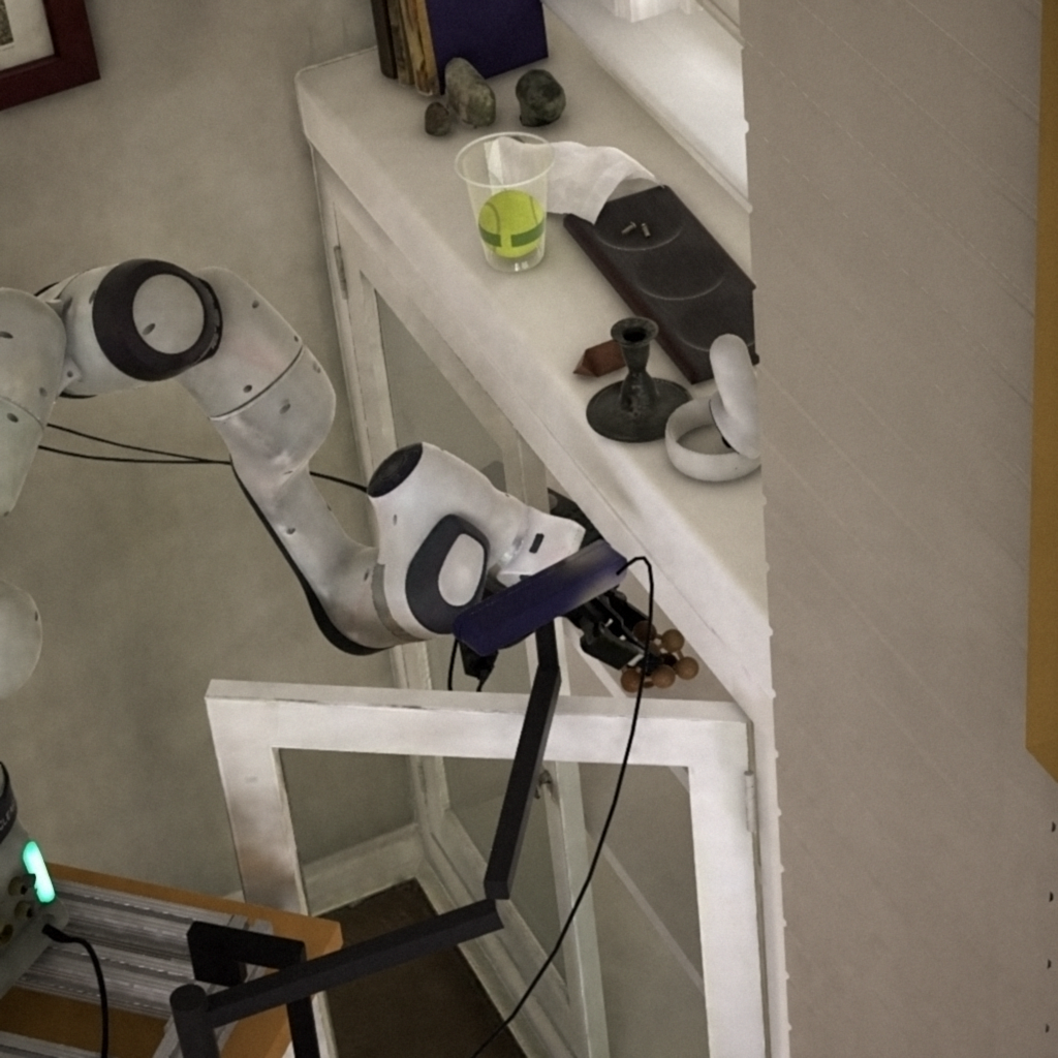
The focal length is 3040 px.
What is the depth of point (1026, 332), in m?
1.858
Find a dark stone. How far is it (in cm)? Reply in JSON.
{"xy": [536, 84], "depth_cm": 310.3}
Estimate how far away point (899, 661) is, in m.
2.222
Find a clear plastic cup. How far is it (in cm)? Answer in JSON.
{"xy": [507, 158], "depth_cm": 291.9}
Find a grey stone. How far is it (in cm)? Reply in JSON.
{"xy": [467, 101], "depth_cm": 311.9}
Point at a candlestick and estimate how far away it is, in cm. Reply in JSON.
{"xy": [630, 408], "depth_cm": 270.9}
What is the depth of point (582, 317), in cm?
285.3
